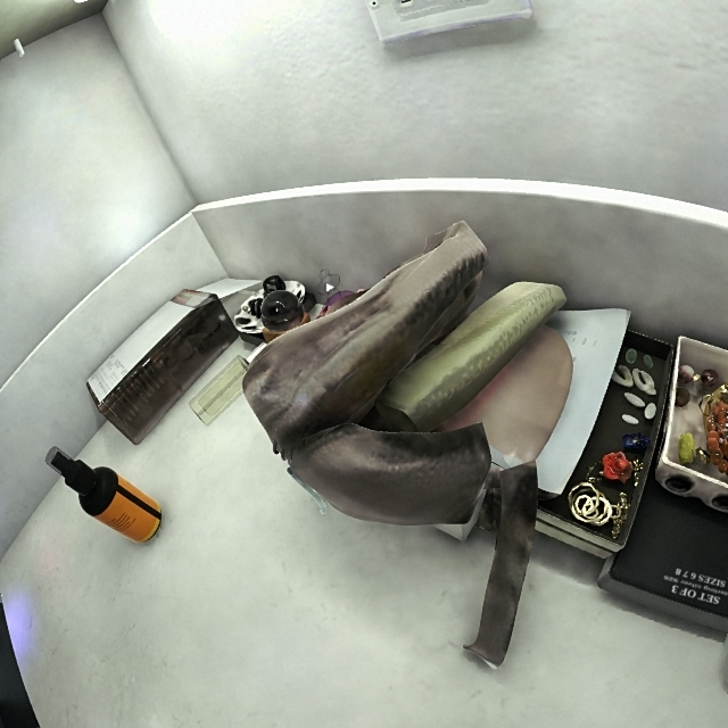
The actual distance between the dark brown box at <201, 337> and the gray cloth bag at <322, 373> is close to 33.8 centimeters.
The dark brown box at <201, 337> is farther from the camera than the white papers at <592, 367> by 22.3 centimeters.
Of the white printed paper at <149, 339> and pixel <377, 638>, the shallower in depth is pixel <377, 638>.
The gray cloth bag at <322, 373> is at a depth of 15.7 centimeters.
The depth of pixel <609, 110> is 15.9 centimeters.
Looking at the orange spray bottle at <146, 518> and pixel <267, 253>, the camera sits closer to the orange spray bottle at <146, 518>.
The real-world distance between pixel <267, 253> and the white papers at <592, 367> is approximately 39.6 centimeters.
